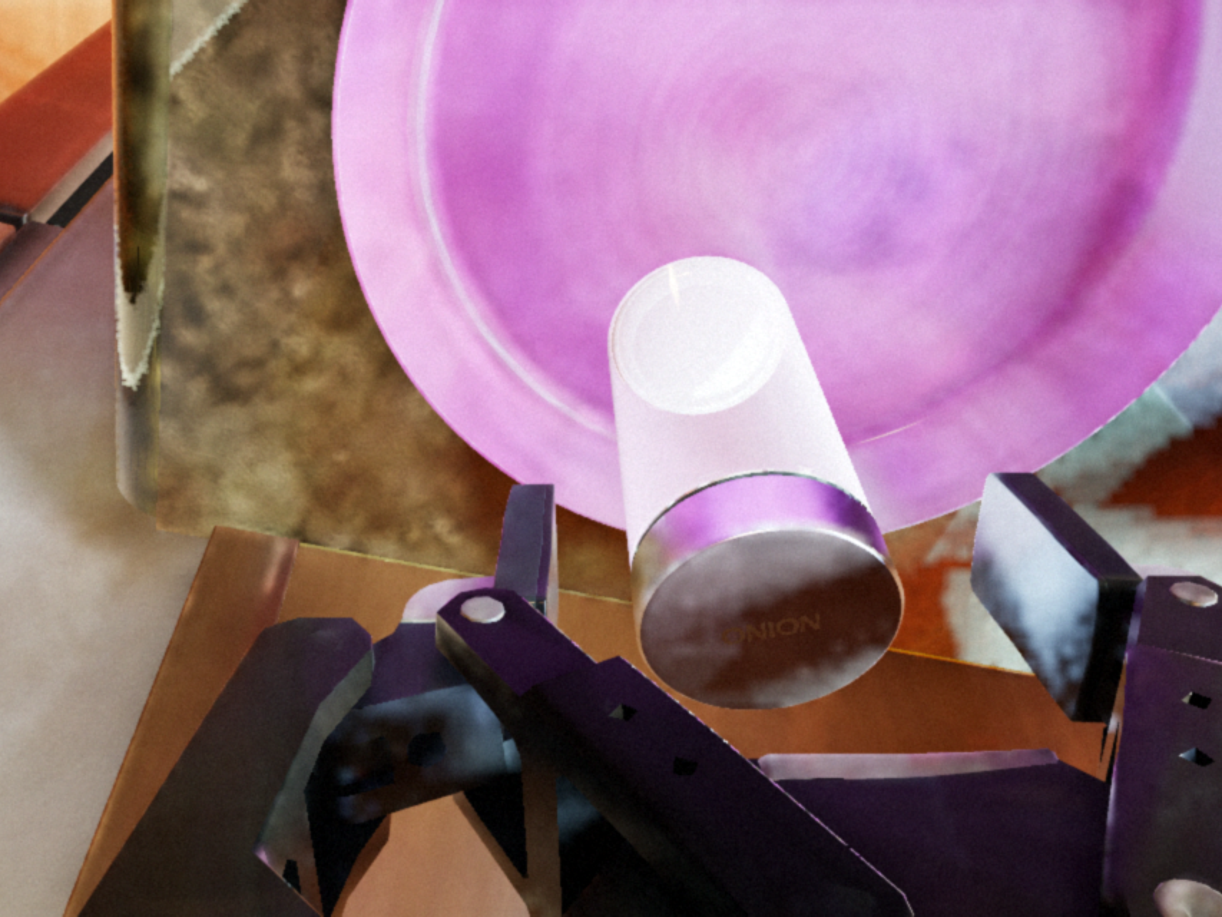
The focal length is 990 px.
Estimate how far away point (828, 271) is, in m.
0.223
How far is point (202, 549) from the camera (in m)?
0.303
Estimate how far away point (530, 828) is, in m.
0.101
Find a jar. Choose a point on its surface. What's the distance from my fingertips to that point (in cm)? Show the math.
Where the fingertips would meet: at (754, 517), depth ≈ 16.9 cm
Jar: at (684, 429), depth ≈ 17.2 cm
Ahead = object depth − fingertip depth = 17.2 − 16.9 = 0.3 cm
Right of the fingertips ≈ -1.2 cm
Down from the fingertips ≈ -1.5 cm
Straight-line distance = √(ahead² + right² + down²) = √(0.3² + (-1.2)² + (-1.5)²) = 1.9 cm
